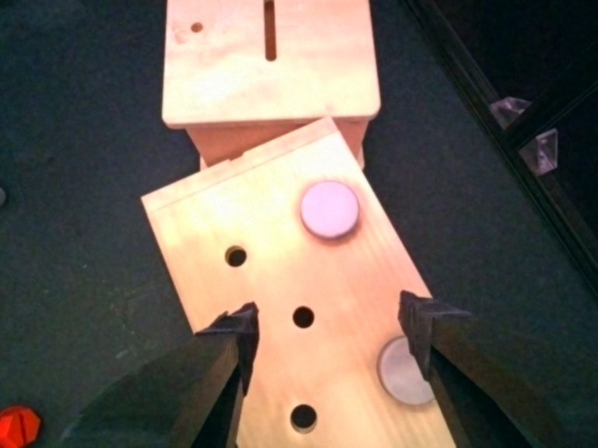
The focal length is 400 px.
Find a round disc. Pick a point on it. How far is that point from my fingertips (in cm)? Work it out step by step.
Where the fingertips would meet: at (327, 304), depth ~ 14.6 cm
Round disc: at (337, 203), depth ~ 22.2 cm
Ahead = object depth - fingertip depth = 22.2 - 14.6 = 7.6 cm
Right of the fingertips ~ 1.1 cm
Down from the fingertips ~ -4.1 cm
Straight-line distance = sqrt(ahead**2 + right**2 + down**2) = sqrt(7.6**2 + 1.1**2 + (-4.1)**2) = 8.7 cm
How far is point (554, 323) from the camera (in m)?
0.337
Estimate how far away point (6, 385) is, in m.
0.328
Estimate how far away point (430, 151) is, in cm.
37.9
